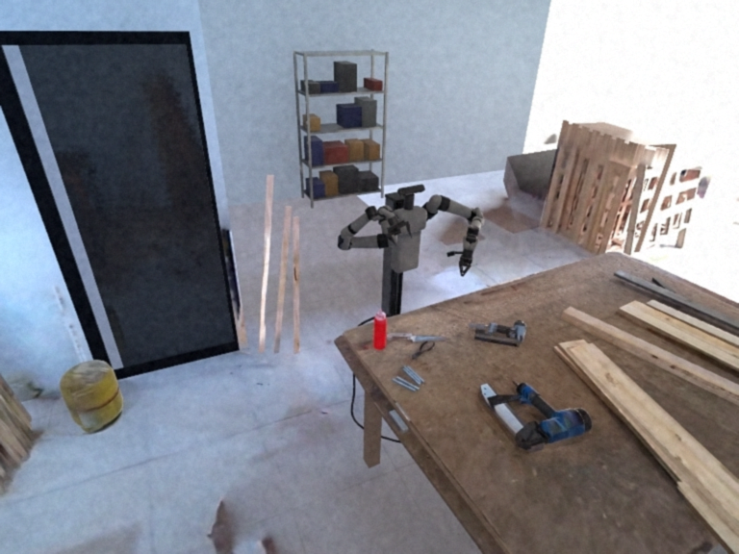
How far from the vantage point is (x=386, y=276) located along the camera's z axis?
3.088 meters

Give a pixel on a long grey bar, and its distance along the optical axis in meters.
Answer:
[649, 288], 2.555 meters

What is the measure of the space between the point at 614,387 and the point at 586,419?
0.277m

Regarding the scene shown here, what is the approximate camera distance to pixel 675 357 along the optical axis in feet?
6.737

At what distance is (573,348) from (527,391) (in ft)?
1.286

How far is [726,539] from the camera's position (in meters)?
1.363

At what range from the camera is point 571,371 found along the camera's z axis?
79.56 inches

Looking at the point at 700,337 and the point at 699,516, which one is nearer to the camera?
the point at 699,516

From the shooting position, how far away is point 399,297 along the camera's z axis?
3.157m

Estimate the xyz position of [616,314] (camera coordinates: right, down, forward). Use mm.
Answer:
(1293, 194, 2407)

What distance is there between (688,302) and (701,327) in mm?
223

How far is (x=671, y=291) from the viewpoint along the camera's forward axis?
252.5 cm

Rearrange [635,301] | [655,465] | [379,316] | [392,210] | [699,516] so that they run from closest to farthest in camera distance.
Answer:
[699,516], [655,465], [379,316], [635,301], [392,210]

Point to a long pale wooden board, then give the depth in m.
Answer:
(614, 383), 1.870 m

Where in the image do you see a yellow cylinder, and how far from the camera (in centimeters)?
(90, 389), 259.6 centimeters

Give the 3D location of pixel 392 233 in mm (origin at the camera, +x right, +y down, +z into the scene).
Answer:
(121, -235, 2468)

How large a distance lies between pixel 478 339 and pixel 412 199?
94.3 cm

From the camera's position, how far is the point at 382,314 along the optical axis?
2053 mm

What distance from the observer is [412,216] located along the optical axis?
8.844 feet

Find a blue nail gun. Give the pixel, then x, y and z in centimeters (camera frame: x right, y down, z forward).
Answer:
(574,425), at (73.8, 53.4, 165.1)

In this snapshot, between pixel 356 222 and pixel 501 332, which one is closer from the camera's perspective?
pixel 501 332
